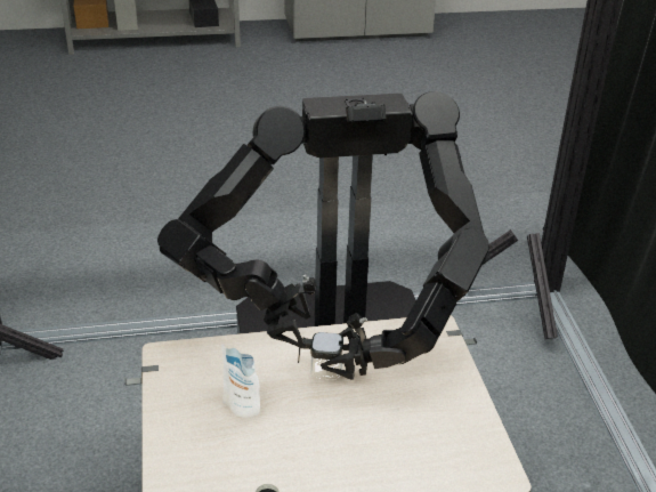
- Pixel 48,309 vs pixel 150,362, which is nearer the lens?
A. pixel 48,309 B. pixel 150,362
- B
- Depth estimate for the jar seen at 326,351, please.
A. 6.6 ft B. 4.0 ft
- A
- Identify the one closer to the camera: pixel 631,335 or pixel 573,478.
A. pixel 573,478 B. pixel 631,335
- A
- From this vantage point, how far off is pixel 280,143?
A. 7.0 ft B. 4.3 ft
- A
